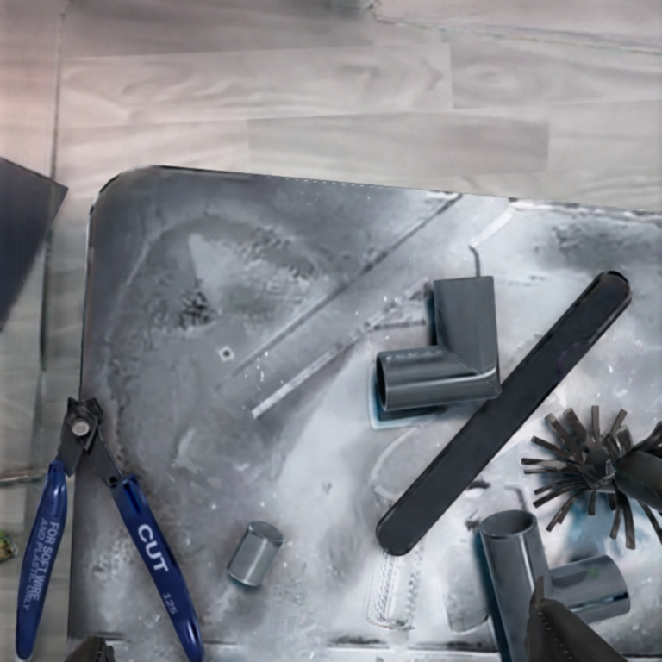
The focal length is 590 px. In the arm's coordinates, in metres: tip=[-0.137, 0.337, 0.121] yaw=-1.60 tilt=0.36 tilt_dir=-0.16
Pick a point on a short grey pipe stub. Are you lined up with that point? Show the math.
Short grey pipe stub: at (254, 561)
Where the gripper would land: (298, 405)
Gap right in the image ≈ -0.024 m
Gap up in the image ≈ -0.068 m
Image right, in the arm's axes = (cos(yaw), sin(yaw)) = (cos(-1.60), sin(-1.60)) = (-0.029, -1.000)
Image up, in the arm's axes = (-sin(yaw), cos(yaw)) = (1.000, -0.029)
Move = gap right · image right + gap up · image up = -0.024 · (-0.029, -1.000) + (-0.068) · (1.000, -0.029) = (-0.067, 0.026) m
New position = tip + move = (-0.137, 0.337) + (-0.067, 0.026) = (-0.204, 0.363) m
Distance to move = √((-0.067)² + 0.026²) = 0.072 m
Lined up (within 0.02 m)? 0.072 ≥ 0.02, so no
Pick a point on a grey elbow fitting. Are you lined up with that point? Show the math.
Grey elbow fitting: at (402, 382)
Where the gripper would land: (298, 405)
Gap right in the image ≈ 0.047 m
Gap up in the image ≈ 0.013 m
Image right, in the arm's axes = (cos(yaw), sin(yaw)) = (cos(-1.60), sin(-1.60)) = (-0.029, -1.000)
Image up, in the arm's axes = (-sin(yaw), cos(yaw)) = (1.000, -0.029)
Move = gap right · image right + gap up · image up = 0.047 · (-0.029, -1.000) + 0.013 · (1.000, -0.029) = (0.012, -0.047) m
New position = tip + move = (-0.137, 0.337) + (0.012, -0.047) = (-0.125, 0.290) m
Distance to move = √(0.012² + (-0.047)²) = 0.049 m
Lined up (within 0.02 m)? 0.049 ≥ 0.02, so no
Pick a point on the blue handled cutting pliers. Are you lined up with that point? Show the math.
Blue handled cutting pliers: at (52, 521)
Where the gripper would land: (298, 405)
Gap right in the image ≈ -0.116 m
Gap up in the image ≈ -0.045 m
Image right, in the arm's axes = (cos(yaw), sin(yaw)) = (cos(-1.60), sin(-1.60)) = (-0.029, -1.000)
Image up, in the arm's axes = (-sin(yaw), cos(yaw)) = (1.000, -0.029)
Move = gap right · image right + gap up · image up = -0.116 · (-0.029, -1.000) + (-0.045) · (1.000, -0.029) = (-0.042, 0.117) m
New position = tip + move = (-0.137, 0.337) + (-0.042, 0.117) = (-0.179, 0.454) m
Distance to move = √((-0.042)² + 0.117²) = 0.124 m
Lined up (within 0.02 m)? 0.124 ≥ 0.02, so no
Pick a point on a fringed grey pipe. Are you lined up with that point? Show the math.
Fringed grey pipe: at (640, 484)
Where the gripper would land: (298, 405)
Gap right in the image ≈ 0.140 m
Gap up in the image ≈ -0.030 m
Image right, in the arm's axes = (cos(yaw), sin(yaw)) = (cos(-1.60), sin(-1.60)) = (-0.029, -1.000)
Image up, in the arm's axes = (-sin(yaw), cos(yaw)) = (1.000, -0.029)
Move = gap right · image right + gap up · image up = 0.140 · (-0.029, -1.000) + (-0.030) · (1.000, -0.029) = (-0.034, -0.139) m
New position = tip + move = (-0.137, 0.337) + (-0.034, -0.139) = (-0.171, 0.198) m
Distance to move = √((-0.034)² + (-0.139)²) = 0.143 m
Lined up (within 0.02 m)? 0.143 ≥ 0.02, so no
